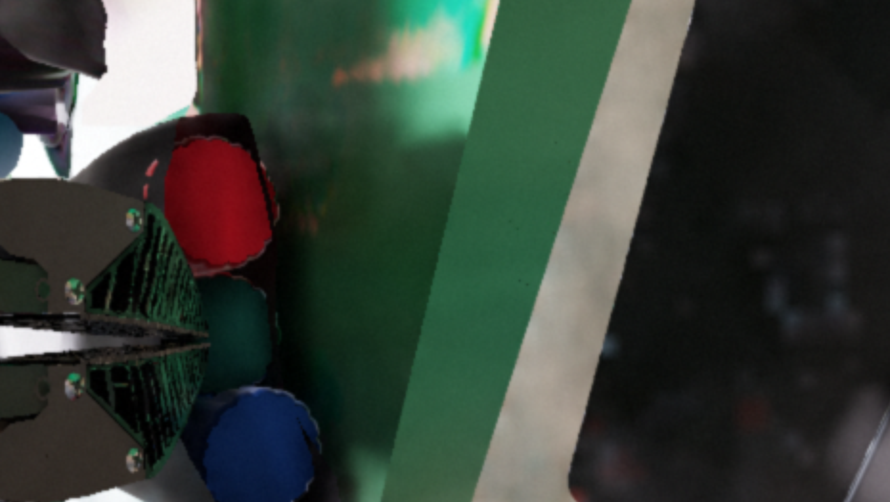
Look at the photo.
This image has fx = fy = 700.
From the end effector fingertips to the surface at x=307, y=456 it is 0.046 metres.
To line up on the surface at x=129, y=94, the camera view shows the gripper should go up.
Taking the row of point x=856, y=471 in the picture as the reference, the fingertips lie above it.
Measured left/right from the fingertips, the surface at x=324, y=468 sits 0.035 metres right.
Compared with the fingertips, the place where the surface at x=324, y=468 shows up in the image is lower.
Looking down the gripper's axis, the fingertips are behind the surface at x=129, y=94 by 0.025 metres.
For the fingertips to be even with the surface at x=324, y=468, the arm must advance 0.008 metres.
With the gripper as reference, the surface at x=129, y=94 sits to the left.
